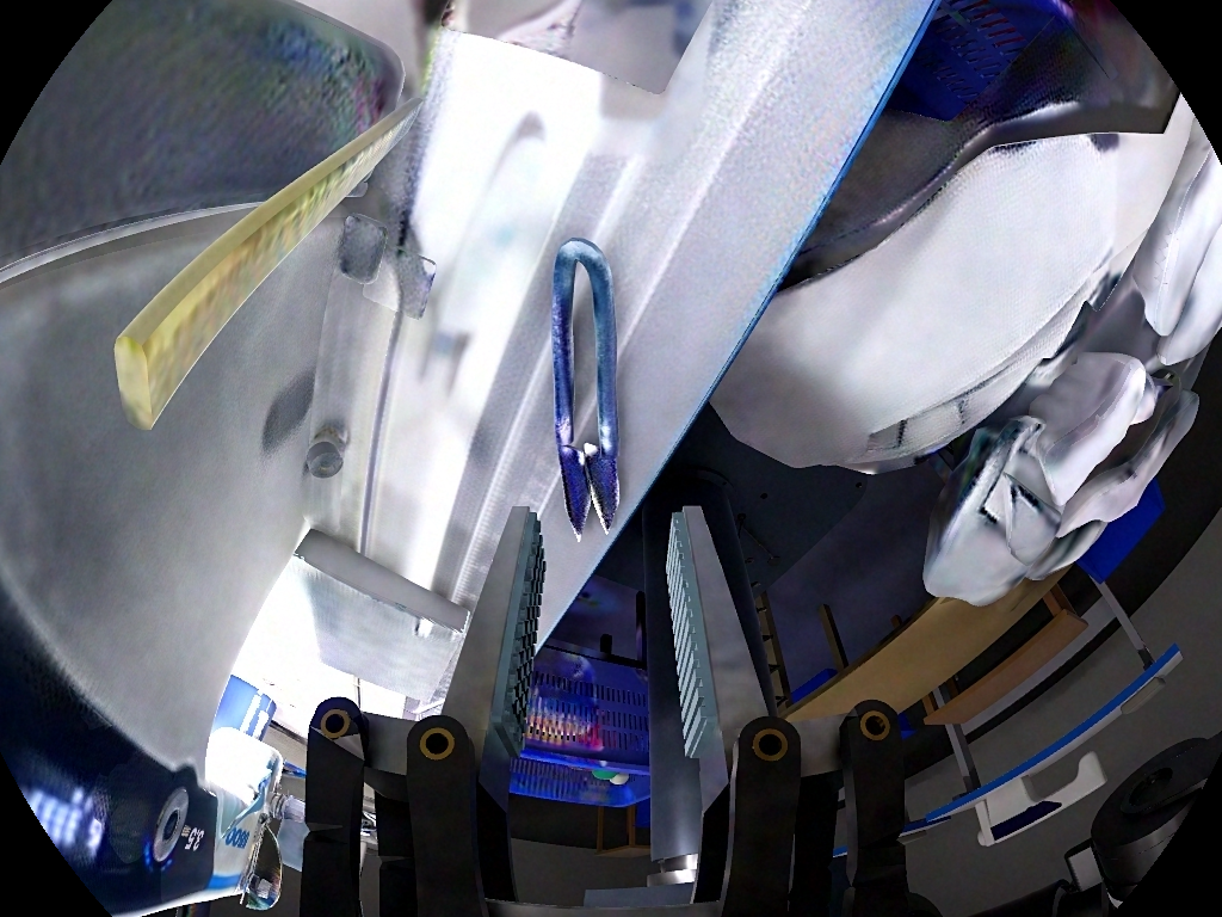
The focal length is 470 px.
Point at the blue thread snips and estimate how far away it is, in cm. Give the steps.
Pixel: (605, 385)
Edge pixels: (553, 390), (616, 388)
Span in the image = √((616 - 553)² + (390 - 388)²) = 63 px
Physical span ≈ 2.2 cm
Distance = focal length · physical span / span in the image = 470 · 2.2 / 63 = 16.4 cm
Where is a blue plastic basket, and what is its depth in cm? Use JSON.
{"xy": [621, 678], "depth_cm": 104.8}
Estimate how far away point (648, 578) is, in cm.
65.8
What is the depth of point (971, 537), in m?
0.336
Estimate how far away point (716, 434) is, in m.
0.732
